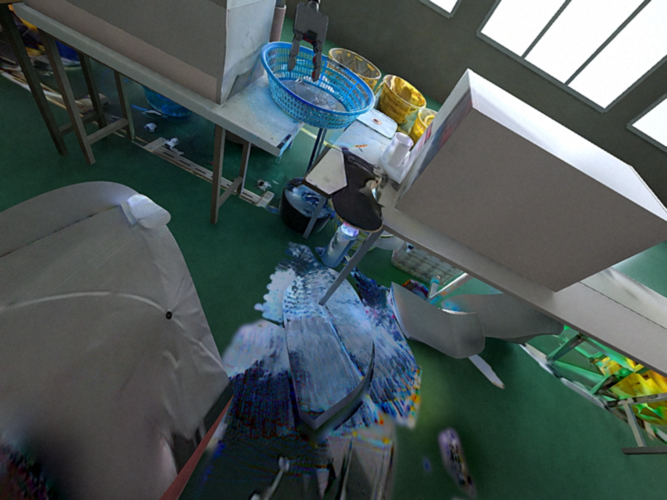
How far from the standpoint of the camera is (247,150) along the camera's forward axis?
1.560 m

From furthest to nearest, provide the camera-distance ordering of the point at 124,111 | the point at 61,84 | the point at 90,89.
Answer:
the point at 124,111, the point at 90,89, the point at 61,84

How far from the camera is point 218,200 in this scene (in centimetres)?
149.1

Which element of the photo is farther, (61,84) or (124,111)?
(124,111)

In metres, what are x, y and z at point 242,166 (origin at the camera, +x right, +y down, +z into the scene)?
(-0.527, -0.482, 1.651)

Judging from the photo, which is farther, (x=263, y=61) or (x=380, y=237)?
(x=380, y=237)

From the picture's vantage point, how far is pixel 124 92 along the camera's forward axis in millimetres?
1526

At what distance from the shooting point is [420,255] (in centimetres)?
180.0

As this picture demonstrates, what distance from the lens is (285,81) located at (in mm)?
1379

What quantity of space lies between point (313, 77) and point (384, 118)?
873mm

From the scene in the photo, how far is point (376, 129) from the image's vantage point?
6.253 ft

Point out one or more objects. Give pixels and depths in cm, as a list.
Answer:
- blue mesh basket [371, 96]: 133.3 cm

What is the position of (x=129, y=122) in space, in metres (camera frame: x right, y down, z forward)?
(-1.190, -0.744, 1.662)

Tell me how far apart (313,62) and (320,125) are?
32.2cm

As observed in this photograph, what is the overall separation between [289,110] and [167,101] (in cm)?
121.1

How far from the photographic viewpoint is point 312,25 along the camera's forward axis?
49.63 inches

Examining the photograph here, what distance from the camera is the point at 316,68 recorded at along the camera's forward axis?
4.336 feet

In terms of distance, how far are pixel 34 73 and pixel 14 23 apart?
185 mm
